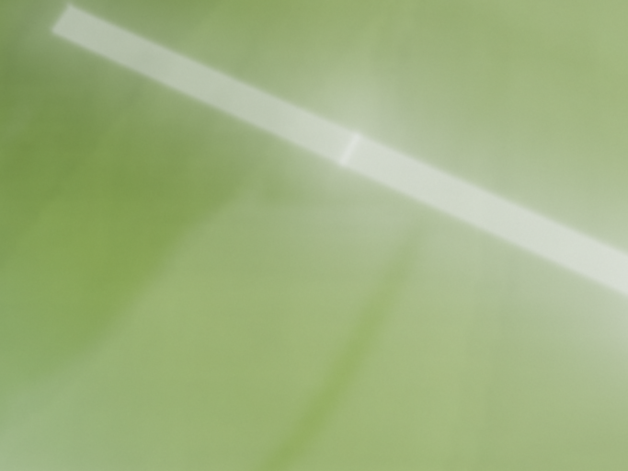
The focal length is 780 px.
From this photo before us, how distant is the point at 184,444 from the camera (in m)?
0.077

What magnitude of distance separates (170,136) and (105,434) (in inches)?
1.35

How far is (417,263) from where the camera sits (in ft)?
0.277

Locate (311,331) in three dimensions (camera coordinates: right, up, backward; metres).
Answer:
(0.000, -0.010, -0.082)

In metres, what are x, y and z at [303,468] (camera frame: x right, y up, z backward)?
(-0.001, -0.023, -0.076)

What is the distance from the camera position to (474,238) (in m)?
0.085

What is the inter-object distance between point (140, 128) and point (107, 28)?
15 millimetres

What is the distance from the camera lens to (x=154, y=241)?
0.282ft

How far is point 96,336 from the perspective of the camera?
82 mm

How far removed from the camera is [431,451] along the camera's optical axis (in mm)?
76

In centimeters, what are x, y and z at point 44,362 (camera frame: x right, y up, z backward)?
(-2.8, -1.3, -8.1)

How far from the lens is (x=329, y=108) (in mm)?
92

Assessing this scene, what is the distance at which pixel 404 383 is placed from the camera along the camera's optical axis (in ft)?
0.259

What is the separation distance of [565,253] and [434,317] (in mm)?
16

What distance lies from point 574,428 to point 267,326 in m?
0.033

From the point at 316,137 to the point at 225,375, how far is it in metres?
0.029

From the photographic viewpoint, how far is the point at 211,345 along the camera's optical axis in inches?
3.20

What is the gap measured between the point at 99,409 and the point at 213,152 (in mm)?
31
